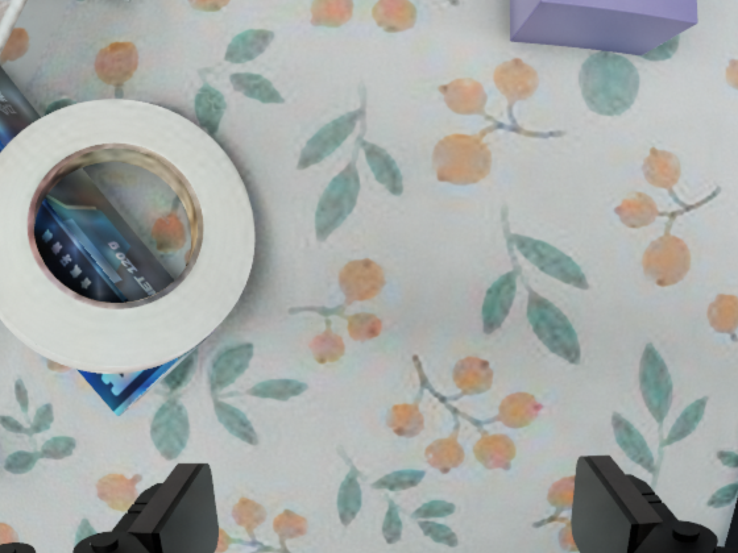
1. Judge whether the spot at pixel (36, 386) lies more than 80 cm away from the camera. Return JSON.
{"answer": false}
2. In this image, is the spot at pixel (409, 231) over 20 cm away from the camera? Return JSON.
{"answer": true}
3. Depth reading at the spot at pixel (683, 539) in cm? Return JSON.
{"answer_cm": 9.4}
